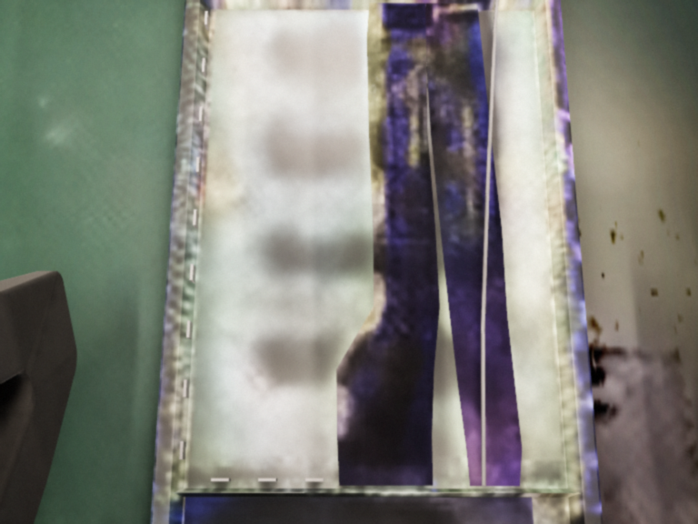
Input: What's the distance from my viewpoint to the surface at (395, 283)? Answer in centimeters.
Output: Approx. 14.8 cm.
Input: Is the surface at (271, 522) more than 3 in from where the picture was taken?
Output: Yes.
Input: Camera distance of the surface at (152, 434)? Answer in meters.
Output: Approx. 0.145 m.
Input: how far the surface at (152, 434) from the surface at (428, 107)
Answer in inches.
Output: Approx. 3.2 in.
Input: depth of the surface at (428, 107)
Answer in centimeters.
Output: Approx. 15.8 cm.
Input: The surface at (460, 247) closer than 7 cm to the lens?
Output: No.
